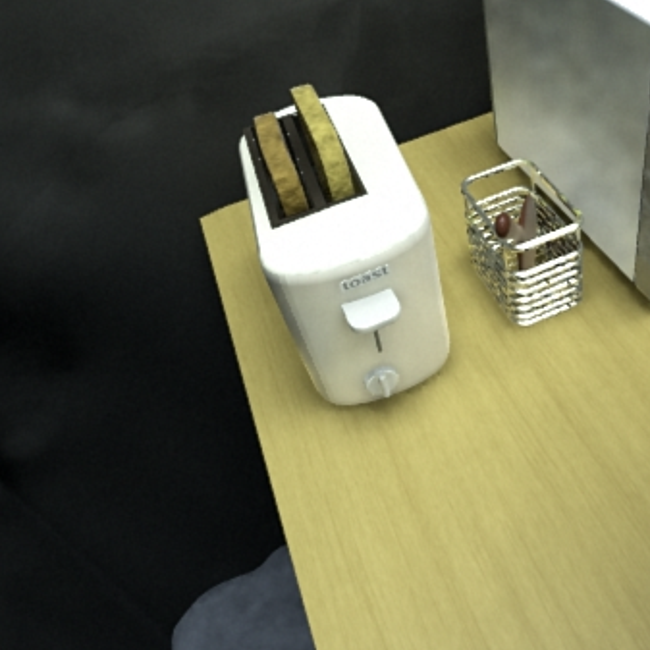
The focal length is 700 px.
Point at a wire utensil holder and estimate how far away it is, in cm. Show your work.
Location: (481, 245)
Endpoints: (499, 166), (555, 315)
Size in pixels = √((555 - 499)² + (315 - 166)²) = 159 px
Real size ≈ 14.1 cm
Depth = focal length × real size / size in pixels = 700 × 14.1 / 159 = 62.1 cm
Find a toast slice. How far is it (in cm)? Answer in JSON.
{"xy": [336, 176], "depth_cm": 50.8}
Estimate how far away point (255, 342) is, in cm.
65.1
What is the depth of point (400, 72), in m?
0.789
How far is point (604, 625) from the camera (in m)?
0.438
